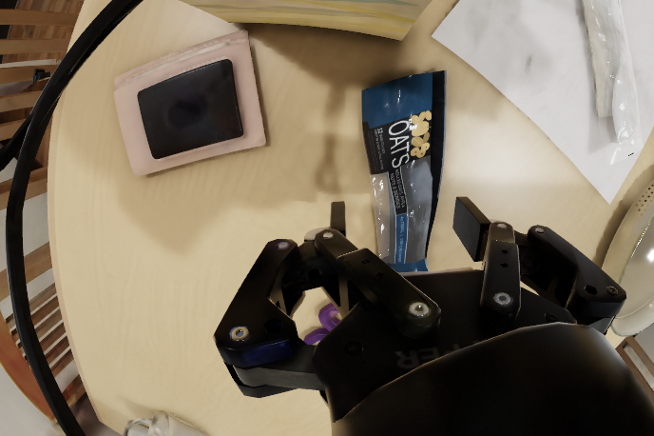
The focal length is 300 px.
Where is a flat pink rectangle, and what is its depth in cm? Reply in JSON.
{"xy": [222, 99], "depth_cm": 15.6}
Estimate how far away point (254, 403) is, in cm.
30.5
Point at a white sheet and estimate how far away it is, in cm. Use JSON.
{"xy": [529, 16], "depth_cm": 14.2}
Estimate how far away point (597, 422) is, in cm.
2.4
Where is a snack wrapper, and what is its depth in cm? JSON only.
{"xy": [395, 117], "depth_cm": 15.9}
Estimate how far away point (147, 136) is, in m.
0.159
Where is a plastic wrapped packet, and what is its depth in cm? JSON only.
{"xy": [627, 132], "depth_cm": 15.1}
